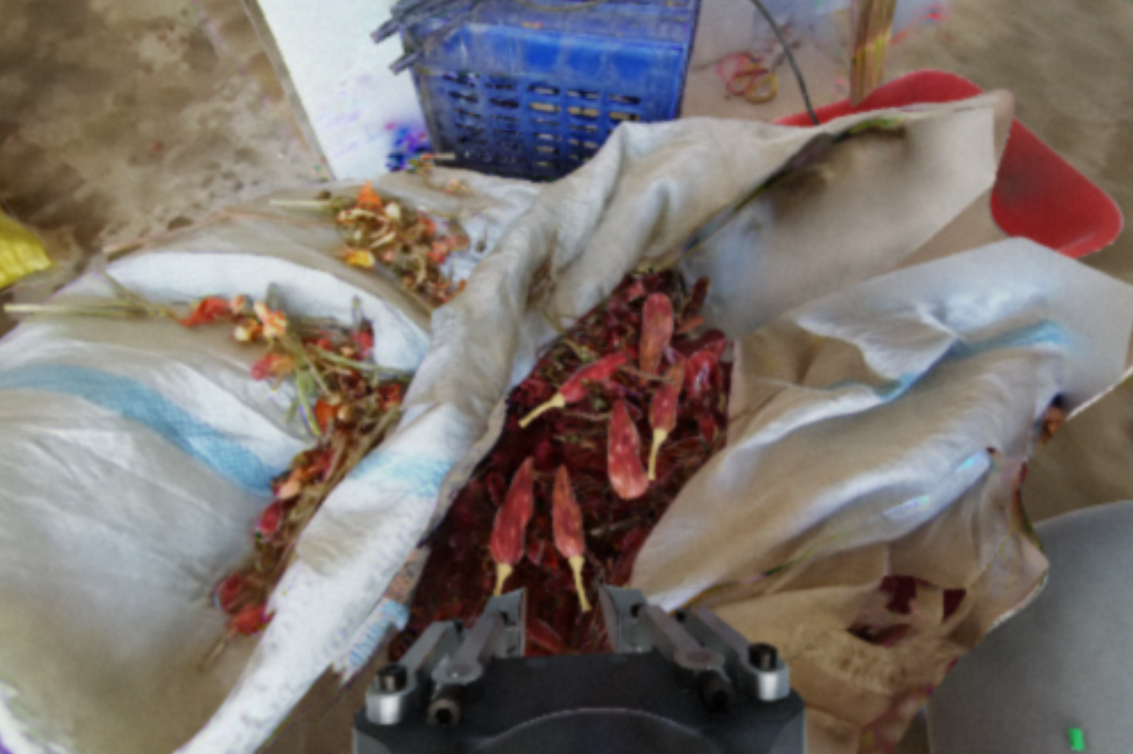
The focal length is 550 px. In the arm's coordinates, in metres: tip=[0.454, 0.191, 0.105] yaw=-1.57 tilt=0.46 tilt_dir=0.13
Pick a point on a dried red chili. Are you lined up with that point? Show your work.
Dried red chili: at (617, 460)
Going straight down, the gripper lands at: (573, 631)
Gap right in the picture: about 0.038 m
Gap up in the picture: about 0.101 m
Picture right, in the arm's axes = (cos(yaw), sin(yaw)) = (cos(-1.57), sin(-1.57)) = (0.001, -1.000)
Picture up, in the arm's axes = (-sin(yaw), cos(yaw)) = (1.000, 0.001)
Move = gap right * picture right + gap up * picture up = 0.038 * (0.001, -1.000) + 0.101 * (1.000, 0.001) = (0.101, -0.038) m
Goal = tip + move = (0.454, 0.191) + (0.101, -0.038) = (0.555, 0.153) m
Distance to move = sqrt(0.101^2 + (-0.038)^2) = 0.108 m
Lined up (within 0.02 m)? 0.108 >= 0.02, so no
